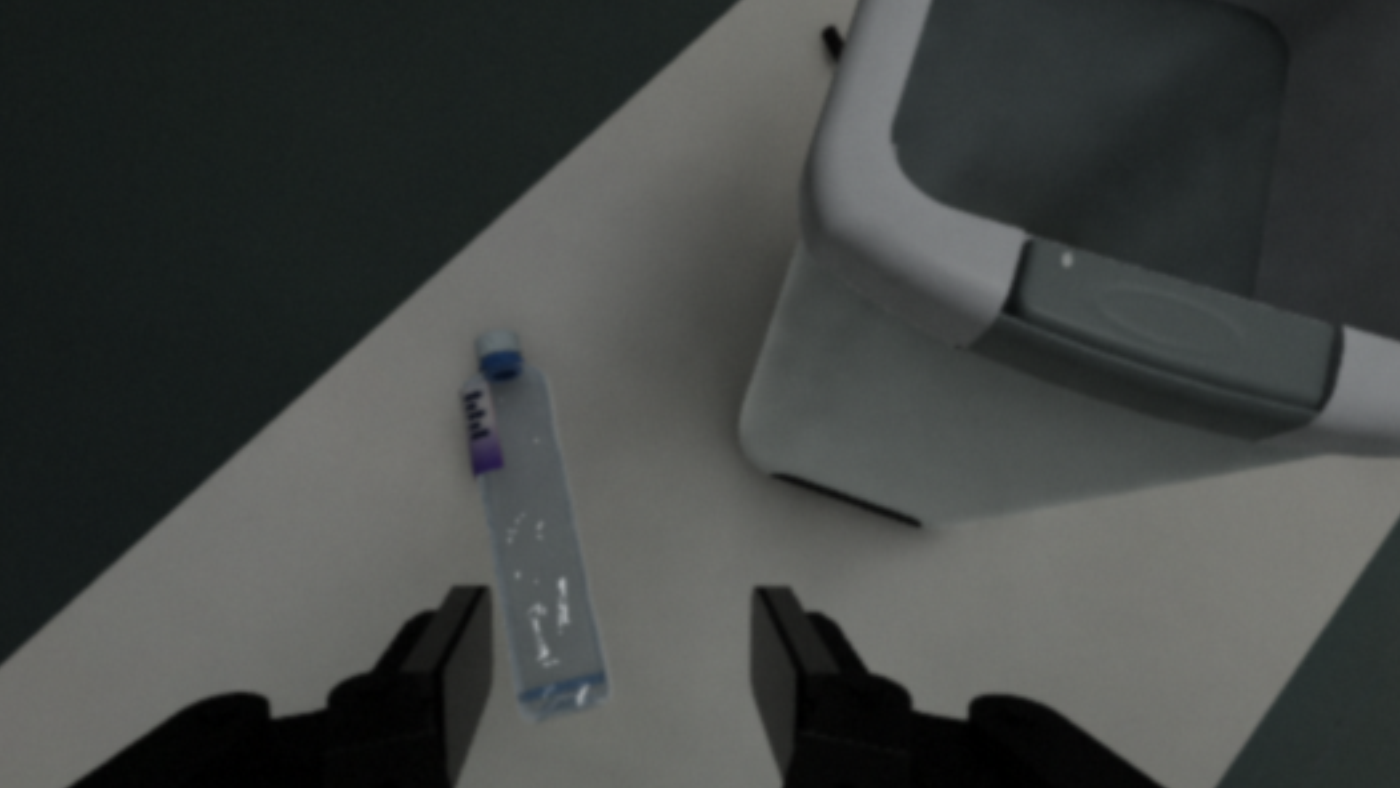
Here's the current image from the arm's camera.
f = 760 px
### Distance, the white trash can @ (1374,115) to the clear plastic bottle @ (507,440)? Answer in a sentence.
They're about 40.5 cm apart.

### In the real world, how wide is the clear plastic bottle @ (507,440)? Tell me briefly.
5.3 cm or so.

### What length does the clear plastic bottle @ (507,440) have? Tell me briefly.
Maybe 22.5 cm.

